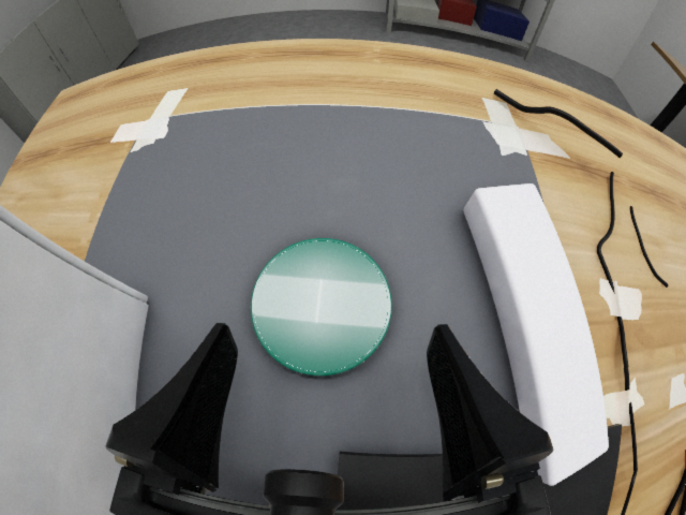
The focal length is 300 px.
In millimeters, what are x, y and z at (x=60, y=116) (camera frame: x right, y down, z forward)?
(-458, -229, 295)

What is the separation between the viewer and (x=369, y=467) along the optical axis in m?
0.14

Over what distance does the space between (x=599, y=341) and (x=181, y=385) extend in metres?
0.27

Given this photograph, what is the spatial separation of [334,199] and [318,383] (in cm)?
12.6

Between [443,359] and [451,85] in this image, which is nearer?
[443,359]

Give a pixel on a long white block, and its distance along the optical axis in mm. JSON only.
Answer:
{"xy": [575, 399], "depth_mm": 129}

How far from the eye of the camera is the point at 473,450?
7.6 centimetres

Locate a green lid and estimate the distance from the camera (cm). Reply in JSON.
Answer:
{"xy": [307, 311], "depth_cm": 17.6}

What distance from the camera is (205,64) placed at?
29.7cm

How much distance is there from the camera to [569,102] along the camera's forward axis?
276mm

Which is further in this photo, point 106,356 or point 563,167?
point 563,167

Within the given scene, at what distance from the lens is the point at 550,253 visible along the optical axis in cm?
16.4

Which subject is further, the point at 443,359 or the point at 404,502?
the point at 404,502

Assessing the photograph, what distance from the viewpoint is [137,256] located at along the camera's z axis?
0.20m

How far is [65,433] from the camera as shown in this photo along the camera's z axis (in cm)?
8.6

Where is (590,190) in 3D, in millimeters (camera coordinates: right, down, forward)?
(244, -66, 222)

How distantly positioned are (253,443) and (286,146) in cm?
22.0

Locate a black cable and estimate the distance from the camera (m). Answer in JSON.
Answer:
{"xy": [598, 247], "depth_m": 0.195}

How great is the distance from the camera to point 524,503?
6.0 centimetres

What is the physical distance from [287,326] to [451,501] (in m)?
0.13
